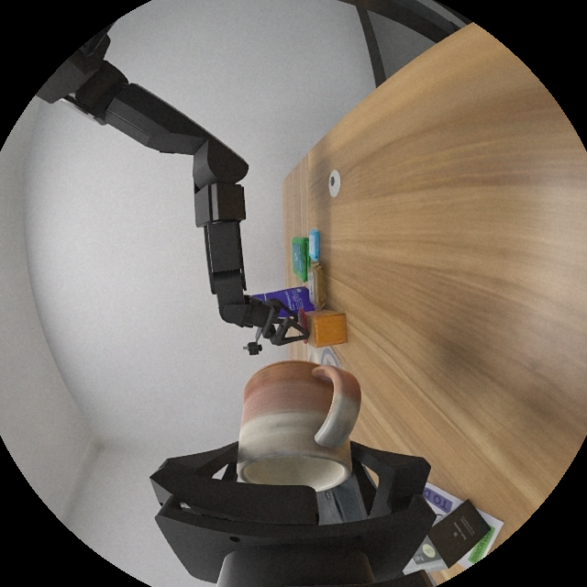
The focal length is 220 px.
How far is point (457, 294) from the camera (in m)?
0.198
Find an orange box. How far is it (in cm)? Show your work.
Pixel: (325, 332)
Endpoints: (308, 329), (346, 326)
Size in pixels = √((346 − 308)² + (329 − 326)²) = 38 px
Actual size ≈ 8.6 cm
Depth = focal length × actual size ÷ size in pixels = 220 × 8.6 ÷ 38 = 49.8 cm
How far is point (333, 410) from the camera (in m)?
0.107
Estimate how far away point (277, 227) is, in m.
1.164
